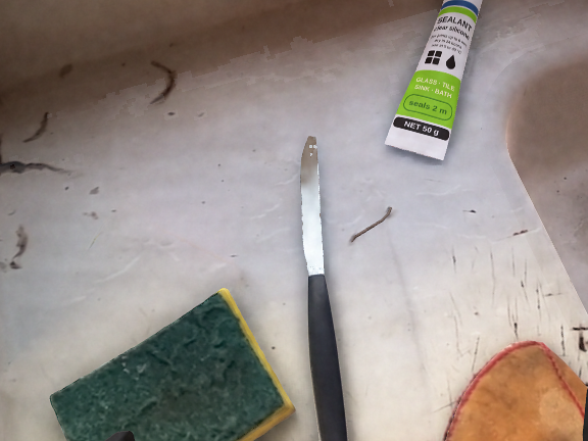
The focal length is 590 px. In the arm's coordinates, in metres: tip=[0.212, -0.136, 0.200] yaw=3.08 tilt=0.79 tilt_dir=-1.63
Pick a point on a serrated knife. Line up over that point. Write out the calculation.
Serrated knife: at (331, 412)
Going straight down, the gripper lands: below the image
Error right in the image ≈ -0.016 m
Error up in the image ≈ 0.020 m
Image right, in the arm's axes = (cos(yaw), sin(yaw)) = (cos(3.08), sin(3.08)) = (-0.998, 0.062)
Image up, in the arm's axes = (-sin(yaw), cos(yaw)) = (-0.062, -0.998)
Move = error right × image right + error up × image up = -0.016 × (-0.998, 0.062) + 0.020 × (-0.062, -0.998) = (0.015, -0.021) m
Goal = tip + move = (0.212, -0.136) + (0.015, -0.021) = (0.227, -0.157) m
Distance to move = √(0.015² + (-0.021)²) = 0.026 m
Lined up before moving (within 0.02 m)? 0.026 ≥ 0.02, so no
